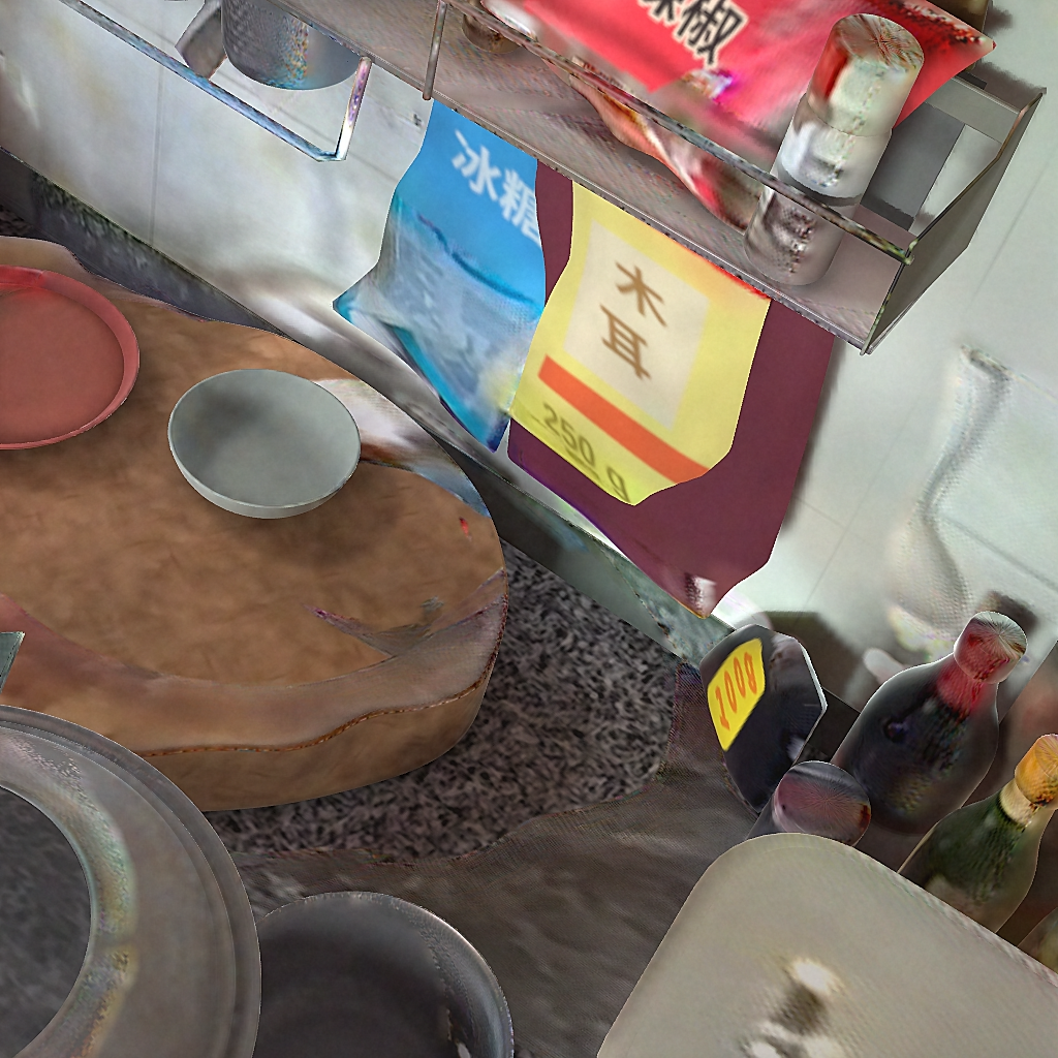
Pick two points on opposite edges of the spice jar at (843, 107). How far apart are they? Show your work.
Real span ≈ 4.4 cm
Opposite edges: (806, 91), (891, 129)
Span in the image = sqrt((891 - 806)^2 + (129 - 91)^2) = 93 px
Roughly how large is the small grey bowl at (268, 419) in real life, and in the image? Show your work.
Real span ≈ 13.1 cm
Opposite edges: (169, 443), (360, 443)
Span in the image = 360 - 169 = 191 px
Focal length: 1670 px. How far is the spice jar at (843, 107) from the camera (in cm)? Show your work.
Distance = focal length * real span / span in the image = 1670 * 4.4 / 93 = 79.0 cm
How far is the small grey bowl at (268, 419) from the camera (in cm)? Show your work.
Distance = focal length * real span / span in the image = 1670 * 13.1 / 191 = 114.5 cm
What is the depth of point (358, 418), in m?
1.229
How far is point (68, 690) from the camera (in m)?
1.025
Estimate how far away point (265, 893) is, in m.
1.048
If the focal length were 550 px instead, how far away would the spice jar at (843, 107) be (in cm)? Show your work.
Distance = focal length * real span / span in the image = 550 * 4.4 / 93 = 26.0 cm
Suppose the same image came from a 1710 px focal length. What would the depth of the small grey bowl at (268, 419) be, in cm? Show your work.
Distance = focal length * real span / span in the image = 1710 * 13.1 / 191 = 117.3 cm
